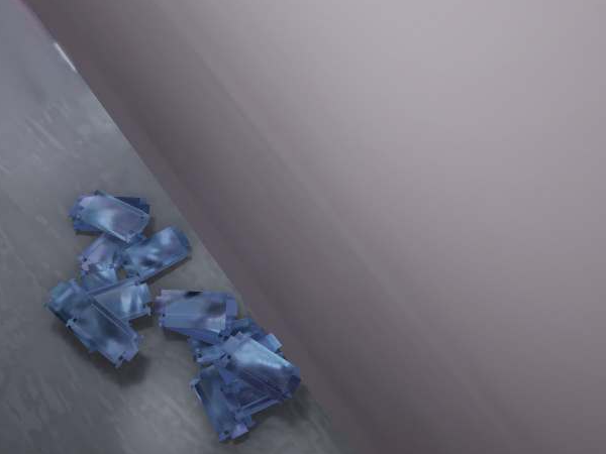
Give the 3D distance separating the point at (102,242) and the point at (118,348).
91 mm
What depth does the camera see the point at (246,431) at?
760 mm
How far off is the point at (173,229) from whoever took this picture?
809 mm
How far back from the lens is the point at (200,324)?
770 mm
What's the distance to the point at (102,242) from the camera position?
799 mm
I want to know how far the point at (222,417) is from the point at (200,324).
65 mm
